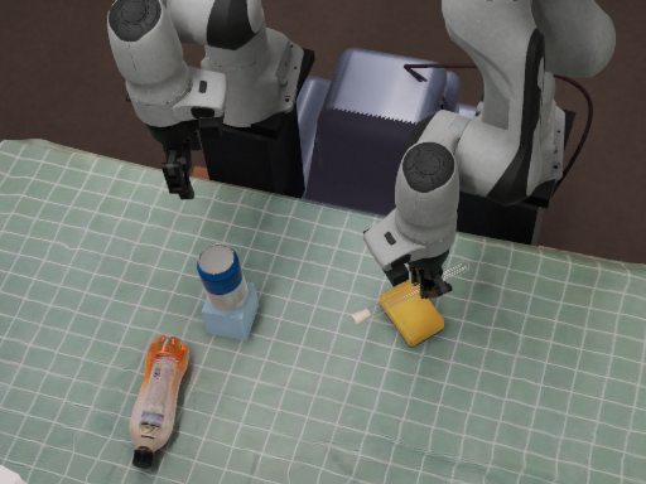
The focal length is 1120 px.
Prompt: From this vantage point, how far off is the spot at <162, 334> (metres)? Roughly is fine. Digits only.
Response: 1.8

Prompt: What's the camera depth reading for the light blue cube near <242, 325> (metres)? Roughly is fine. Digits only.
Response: 1.8

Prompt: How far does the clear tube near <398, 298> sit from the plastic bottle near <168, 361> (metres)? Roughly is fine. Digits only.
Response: 0.4

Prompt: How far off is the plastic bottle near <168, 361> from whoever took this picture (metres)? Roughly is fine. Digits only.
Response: 1.7

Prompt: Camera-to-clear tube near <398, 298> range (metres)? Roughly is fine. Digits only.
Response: 1.8

